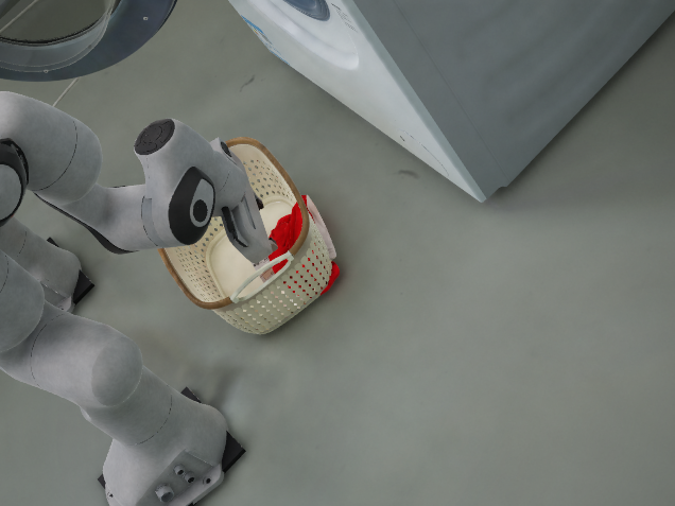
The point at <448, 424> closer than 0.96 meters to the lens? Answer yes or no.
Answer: No.
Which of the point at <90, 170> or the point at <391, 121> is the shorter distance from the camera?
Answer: point at <90, 170>
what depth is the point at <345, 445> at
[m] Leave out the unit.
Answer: 1.93
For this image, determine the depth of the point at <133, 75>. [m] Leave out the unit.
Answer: 2.58
